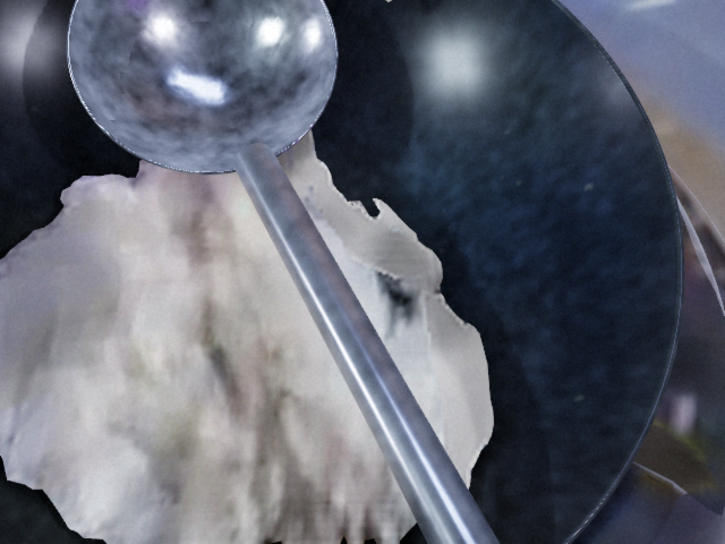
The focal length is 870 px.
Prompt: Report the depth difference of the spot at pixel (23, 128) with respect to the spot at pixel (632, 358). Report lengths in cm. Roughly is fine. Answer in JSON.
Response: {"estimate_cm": 8}

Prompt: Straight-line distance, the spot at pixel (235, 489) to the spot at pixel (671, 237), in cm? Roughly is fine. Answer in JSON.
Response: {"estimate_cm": 21}

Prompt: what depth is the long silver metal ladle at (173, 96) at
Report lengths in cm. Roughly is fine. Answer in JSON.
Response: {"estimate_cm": 44}

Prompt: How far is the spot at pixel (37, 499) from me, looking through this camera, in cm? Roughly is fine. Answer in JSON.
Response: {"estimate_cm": 35}

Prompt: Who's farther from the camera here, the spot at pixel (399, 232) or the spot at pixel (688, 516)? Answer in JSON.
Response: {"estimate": "spot at pixel (399, 232)"}

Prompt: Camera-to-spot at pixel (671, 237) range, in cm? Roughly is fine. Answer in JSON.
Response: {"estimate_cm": 36}

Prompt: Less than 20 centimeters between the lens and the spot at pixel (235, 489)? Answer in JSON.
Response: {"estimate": false}

